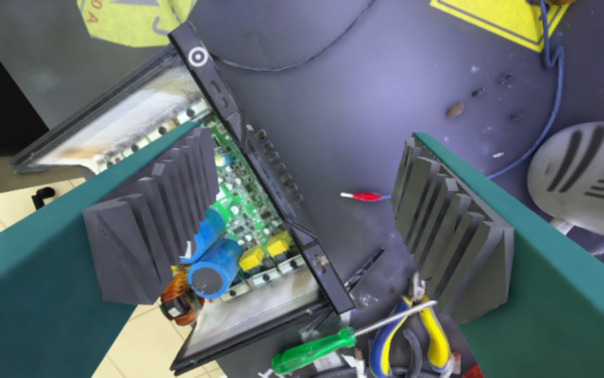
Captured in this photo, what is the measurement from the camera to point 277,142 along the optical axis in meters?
0.225

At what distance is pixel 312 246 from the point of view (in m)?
0.165

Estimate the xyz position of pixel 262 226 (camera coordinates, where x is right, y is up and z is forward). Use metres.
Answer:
(-0.036, -0.034, 0.227)

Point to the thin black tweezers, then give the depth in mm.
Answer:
[358, 275], 245 mm

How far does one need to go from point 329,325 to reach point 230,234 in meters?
0.146

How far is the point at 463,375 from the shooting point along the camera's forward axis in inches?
10.37

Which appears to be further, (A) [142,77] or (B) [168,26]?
(B) [168,26]

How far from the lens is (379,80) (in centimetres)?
20.8

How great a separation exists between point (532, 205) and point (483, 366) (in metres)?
0.254

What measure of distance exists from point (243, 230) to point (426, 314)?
196 millimetres

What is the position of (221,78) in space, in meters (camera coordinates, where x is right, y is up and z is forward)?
(-0.047, 0.065, 0.145)

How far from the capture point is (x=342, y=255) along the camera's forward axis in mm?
246

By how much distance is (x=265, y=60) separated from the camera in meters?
0.210

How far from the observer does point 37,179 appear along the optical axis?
351mm

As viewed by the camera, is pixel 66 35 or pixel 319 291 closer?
pixel 319 291

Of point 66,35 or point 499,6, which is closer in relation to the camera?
point 499,6

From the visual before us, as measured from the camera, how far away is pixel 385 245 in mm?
240

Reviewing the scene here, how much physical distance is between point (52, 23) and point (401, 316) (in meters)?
0.411
